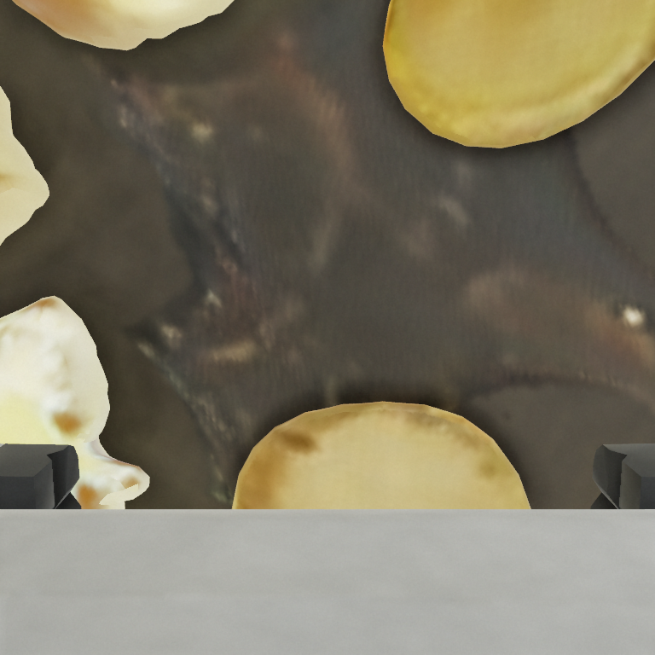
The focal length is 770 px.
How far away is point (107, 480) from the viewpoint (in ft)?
0.622

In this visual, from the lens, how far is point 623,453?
0.355ft

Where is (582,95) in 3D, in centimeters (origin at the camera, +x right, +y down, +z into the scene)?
(6.4, -5.8, 19.3)

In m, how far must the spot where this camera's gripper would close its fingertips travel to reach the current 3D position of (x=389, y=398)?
0.099

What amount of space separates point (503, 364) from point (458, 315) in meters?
0.019

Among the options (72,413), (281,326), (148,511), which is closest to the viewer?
(148,511)

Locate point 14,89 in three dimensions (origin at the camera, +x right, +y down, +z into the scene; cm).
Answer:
(-8.3, -6.3, 20.3)

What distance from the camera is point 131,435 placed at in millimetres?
218

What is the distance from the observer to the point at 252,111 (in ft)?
0.669

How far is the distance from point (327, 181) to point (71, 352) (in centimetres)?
8.0

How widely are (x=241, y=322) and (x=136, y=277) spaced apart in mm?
31

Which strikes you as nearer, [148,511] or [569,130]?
[148,511]

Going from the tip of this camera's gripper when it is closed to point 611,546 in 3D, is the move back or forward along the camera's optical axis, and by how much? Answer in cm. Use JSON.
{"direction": "back", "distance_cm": 6.2}

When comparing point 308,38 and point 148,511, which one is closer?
point 148,511

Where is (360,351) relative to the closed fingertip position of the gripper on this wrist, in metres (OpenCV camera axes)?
(0.008, -0.018, 0.095)

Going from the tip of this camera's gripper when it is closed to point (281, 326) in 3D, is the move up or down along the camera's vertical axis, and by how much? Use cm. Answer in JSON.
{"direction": "up", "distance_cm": 2.5}

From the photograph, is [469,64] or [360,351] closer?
[469,64]

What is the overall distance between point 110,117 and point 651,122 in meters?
0.144

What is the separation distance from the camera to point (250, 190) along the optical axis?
0.207m

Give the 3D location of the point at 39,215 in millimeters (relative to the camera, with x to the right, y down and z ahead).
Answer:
(-78, -30, 208)

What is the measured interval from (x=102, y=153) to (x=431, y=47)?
0.296 feet

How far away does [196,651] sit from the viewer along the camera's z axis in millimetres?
44

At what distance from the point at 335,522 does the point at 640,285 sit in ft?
0.575

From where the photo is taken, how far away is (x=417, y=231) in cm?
20.9

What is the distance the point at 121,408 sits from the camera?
217 mm

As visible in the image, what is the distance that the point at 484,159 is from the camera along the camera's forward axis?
0.206 metres

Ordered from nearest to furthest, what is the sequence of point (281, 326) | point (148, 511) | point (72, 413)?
1. point (148, 511)
2. point (72, 413)
3. point (281, 326)
